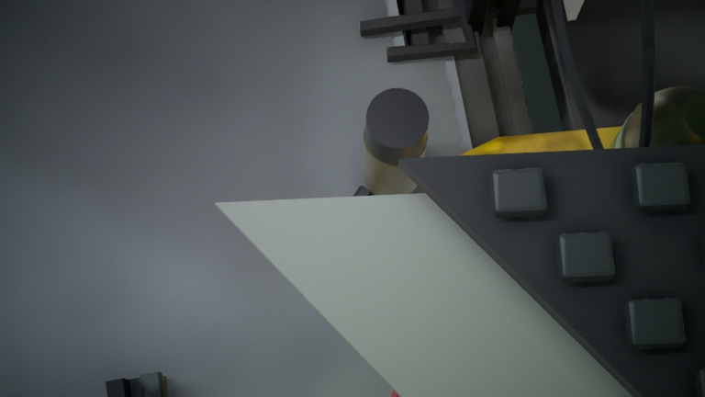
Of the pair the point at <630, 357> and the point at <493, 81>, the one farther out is the point at <493, 81>.
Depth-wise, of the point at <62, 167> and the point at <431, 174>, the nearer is the point at <431, 174>.
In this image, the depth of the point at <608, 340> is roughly 380 mm.
